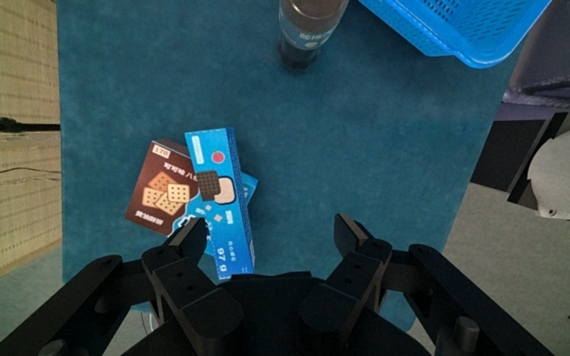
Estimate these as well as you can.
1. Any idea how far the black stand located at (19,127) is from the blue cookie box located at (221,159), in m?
0.648 meters
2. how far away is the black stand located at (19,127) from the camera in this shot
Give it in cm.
54.8 centimeters
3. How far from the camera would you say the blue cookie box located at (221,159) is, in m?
0.282 meters
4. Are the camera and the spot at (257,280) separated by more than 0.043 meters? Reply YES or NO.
YES
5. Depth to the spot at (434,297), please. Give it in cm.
8.1 centimeters
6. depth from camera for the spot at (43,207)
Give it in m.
0.889 meters
